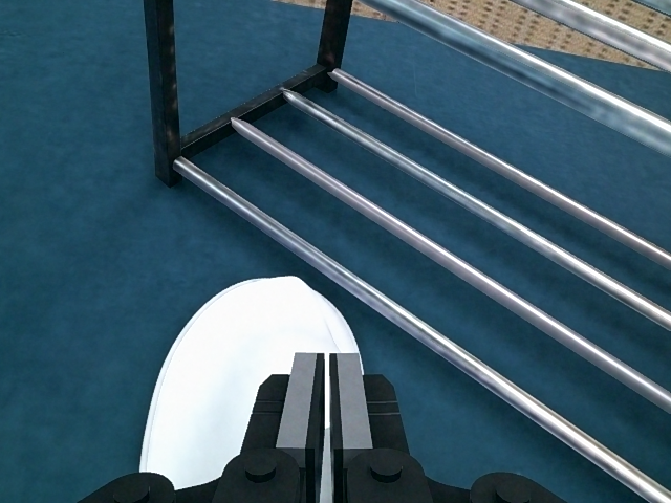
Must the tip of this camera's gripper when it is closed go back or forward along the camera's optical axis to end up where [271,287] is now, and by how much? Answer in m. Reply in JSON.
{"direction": "forward", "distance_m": 0.196}

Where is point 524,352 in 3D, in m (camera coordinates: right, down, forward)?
(0.114, 0.061, 0.345)

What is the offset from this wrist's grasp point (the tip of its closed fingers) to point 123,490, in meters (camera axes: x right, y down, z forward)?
(-0.029, 0.000, -0.045)

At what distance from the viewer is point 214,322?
310mm

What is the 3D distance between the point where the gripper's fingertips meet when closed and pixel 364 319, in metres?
0.215

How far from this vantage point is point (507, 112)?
521mm

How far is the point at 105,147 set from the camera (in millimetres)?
405

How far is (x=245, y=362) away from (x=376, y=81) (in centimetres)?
34.0

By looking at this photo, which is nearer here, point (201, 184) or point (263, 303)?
point (263, 303)

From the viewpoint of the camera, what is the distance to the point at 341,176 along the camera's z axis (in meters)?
0.425

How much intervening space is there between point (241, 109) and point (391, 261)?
0.527 ft

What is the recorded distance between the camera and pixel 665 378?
1.144ft

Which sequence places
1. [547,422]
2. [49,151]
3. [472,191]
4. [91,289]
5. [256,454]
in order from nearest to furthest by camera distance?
[256,454] < [547,422] < [91,289] < [49,151] < [472,191]

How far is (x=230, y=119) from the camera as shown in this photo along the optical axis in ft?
1.350

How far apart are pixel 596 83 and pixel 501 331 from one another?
360mm

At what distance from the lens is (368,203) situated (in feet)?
1.222

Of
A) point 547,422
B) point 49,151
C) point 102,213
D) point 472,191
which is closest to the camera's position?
point 547,422

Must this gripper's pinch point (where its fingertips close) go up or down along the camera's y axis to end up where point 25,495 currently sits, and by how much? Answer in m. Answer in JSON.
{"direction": "down", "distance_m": 0.073}

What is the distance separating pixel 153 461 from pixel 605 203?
0.380 m

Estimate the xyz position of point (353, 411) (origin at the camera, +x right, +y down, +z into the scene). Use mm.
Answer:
(3, 30, 107)

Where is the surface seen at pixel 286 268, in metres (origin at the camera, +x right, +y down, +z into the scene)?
(-0.031, 0.011, 0.358)

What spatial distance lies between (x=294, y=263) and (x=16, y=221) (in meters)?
0.171

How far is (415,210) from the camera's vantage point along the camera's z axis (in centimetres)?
41.4

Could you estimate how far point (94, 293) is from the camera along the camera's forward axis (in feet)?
1.063

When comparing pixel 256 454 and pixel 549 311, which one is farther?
pixel 549 311

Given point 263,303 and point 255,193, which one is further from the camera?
point 255,193

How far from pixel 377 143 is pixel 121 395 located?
243mm
